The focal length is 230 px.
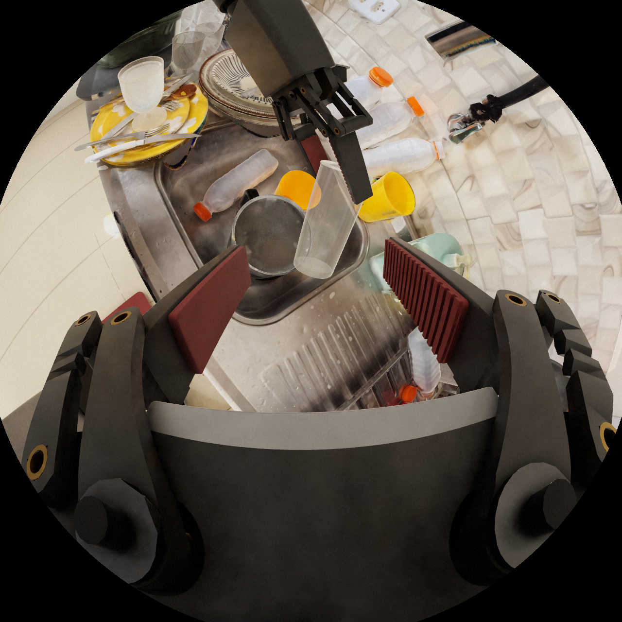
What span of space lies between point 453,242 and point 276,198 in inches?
13.28

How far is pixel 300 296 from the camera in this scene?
1.390 feet

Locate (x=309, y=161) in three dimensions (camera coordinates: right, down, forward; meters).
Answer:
(-0.001, -0.170, 0.218)

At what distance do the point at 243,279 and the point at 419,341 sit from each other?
0.414 m

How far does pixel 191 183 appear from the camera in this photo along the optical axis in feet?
1.318

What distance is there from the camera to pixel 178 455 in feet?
0.064

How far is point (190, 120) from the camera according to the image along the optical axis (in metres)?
0.254

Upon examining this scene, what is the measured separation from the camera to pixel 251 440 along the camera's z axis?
2.2 cm

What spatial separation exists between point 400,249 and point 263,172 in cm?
45.2

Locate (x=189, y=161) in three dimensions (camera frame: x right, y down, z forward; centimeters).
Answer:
(-25.2, -31.1, 35.2)

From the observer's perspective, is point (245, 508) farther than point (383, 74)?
No

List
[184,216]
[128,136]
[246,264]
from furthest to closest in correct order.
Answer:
[184,216] → [128,136] → [246,264]

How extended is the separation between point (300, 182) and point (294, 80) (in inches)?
13.55

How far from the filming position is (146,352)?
4.1cm

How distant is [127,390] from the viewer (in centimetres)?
2.2

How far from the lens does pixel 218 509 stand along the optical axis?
0.048 ft
